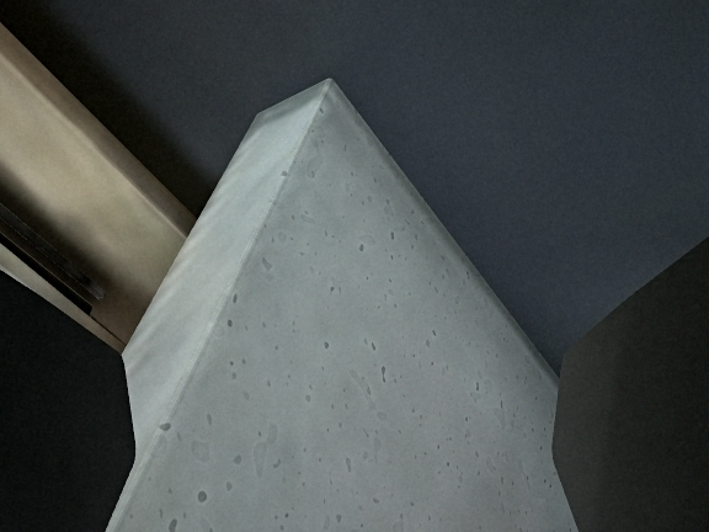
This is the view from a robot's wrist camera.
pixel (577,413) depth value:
6.6 cm.
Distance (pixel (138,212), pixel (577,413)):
25.9 cm.
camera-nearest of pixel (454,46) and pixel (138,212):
Pixel (454,46).
